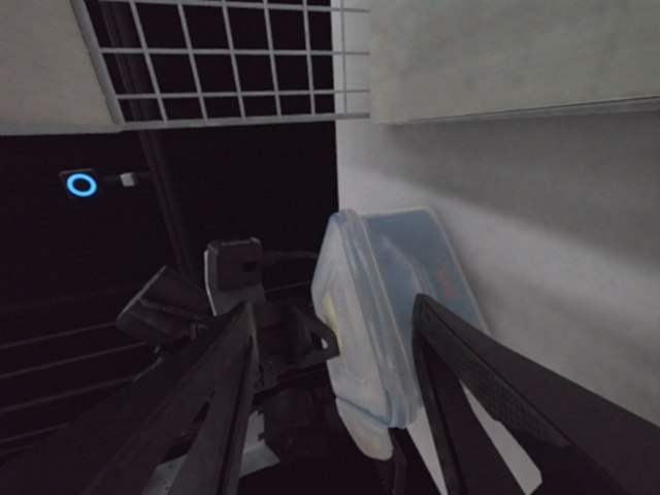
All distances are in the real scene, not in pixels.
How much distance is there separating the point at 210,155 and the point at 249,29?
17.16 inches

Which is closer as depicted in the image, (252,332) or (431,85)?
(252,332)

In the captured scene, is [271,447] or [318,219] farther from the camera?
[318,219]

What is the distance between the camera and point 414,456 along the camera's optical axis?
113.4 cm

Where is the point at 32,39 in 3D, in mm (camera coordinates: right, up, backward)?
(-127, 89, -117)

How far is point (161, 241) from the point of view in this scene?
109.2 centimetres

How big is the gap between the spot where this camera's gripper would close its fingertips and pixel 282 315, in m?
0.18

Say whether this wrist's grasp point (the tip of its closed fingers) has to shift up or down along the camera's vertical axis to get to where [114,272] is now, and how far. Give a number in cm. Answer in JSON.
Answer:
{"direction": "down", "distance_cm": 7.4}

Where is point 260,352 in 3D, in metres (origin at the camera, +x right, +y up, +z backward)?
(-0.047, -0.071, -0.186)

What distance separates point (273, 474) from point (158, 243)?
1.05 meters

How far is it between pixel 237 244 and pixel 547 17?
0.732 feet

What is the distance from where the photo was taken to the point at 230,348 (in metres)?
0.07

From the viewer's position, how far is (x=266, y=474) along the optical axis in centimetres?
112.9

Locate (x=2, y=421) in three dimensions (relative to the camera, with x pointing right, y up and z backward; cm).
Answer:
(-145.1, -77.0, -121.5)

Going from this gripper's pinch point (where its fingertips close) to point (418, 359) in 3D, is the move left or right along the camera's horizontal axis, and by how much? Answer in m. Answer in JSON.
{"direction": "right", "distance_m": 0.028}

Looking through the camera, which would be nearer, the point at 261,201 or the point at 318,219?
the point at 261,201

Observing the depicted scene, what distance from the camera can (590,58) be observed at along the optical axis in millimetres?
75

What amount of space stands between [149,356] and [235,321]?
1.51 m

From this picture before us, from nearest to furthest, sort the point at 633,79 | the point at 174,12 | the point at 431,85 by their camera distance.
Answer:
the point at 633,79
the point at 431,85
the point at 174,12

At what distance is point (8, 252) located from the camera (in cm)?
97.4

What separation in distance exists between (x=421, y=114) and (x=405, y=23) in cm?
5.1

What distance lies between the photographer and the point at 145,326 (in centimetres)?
28.5

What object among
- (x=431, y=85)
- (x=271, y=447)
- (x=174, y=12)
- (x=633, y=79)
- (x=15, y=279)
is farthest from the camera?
(x=15, y=279)

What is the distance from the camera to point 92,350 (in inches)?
45.42

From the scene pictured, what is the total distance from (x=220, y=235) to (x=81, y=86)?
1.05 meters

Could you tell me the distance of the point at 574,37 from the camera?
7.8 centimetres

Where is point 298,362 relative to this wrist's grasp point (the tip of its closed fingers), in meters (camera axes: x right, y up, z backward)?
(-0.031, -0.087, -0.164)
